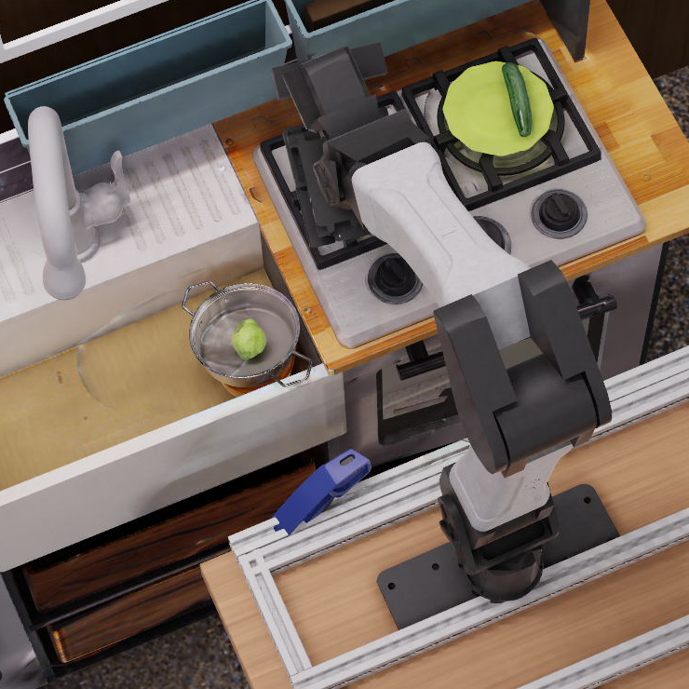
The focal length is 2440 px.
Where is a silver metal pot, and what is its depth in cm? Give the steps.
Position in the image: (223, 317)
Edge pixels: (189, 334), (299, 334)
Span in the image = 299 - 189 = 110 px
Physical span ≈ 9.8 cm
Distance = focal length * physical span / span in the image = 2440 * 9.8 / 110 = 217.4 cm
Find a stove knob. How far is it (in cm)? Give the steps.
Position in the image: (393, 273)
Edge pixels: (382, 262), (407, 293)
Span in the image = sqrt((407 - 382)^2 + (293 - 262)^2) = 40 px
Physical span ≈ 3.4 cm
Distance = focal length * physical span / span in the image = 2440 * 3.4 / 40 = 207.4 cm
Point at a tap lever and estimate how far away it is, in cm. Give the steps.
Position in the image: (99, 195)
Edge pixels: (84, 193), (125, 184)
Span in the image = sqrt((125 - 84)^2 + (193 - 184)^2) = 42 px
Physical span ≈ 3.8 cm
Distance = focal length * physical span / span in the image = 2440 * 3.8 / 42 = 220.8 cm
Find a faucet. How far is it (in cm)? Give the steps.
Position in the image: (50, 143)
Edge pixels: (46, 107), (66, 299)
Span in the image = sqrt((66 - 46)^2 + (299 - 107)^2) = 193 px
Physical span ≈ 15.9 cm
Distance = focal length * physical span / span in the image = 2440 * 15.9 / 193 = 201.0 cm
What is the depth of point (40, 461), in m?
2.196
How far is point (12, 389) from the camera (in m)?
2.240
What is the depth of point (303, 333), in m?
2.179
